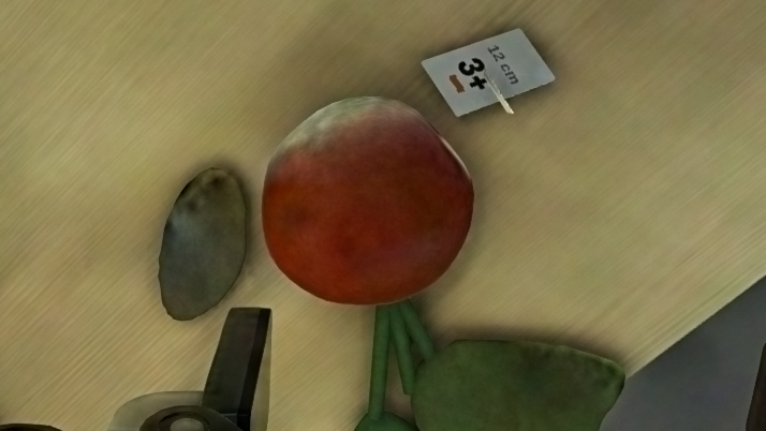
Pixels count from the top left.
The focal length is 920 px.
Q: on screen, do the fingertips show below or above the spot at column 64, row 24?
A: below
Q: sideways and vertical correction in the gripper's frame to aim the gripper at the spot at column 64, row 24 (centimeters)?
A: 15.5 cm left / 2.8 cm up
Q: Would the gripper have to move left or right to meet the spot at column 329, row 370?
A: left
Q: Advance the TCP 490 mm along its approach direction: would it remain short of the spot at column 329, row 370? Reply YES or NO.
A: NO
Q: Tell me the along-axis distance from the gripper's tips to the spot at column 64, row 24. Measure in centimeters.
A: 26.9 cm
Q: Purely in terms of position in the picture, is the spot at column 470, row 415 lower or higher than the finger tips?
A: lower
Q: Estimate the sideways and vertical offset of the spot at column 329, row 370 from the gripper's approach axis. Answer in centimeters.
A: 3.5 cm left / 12.0 cm down
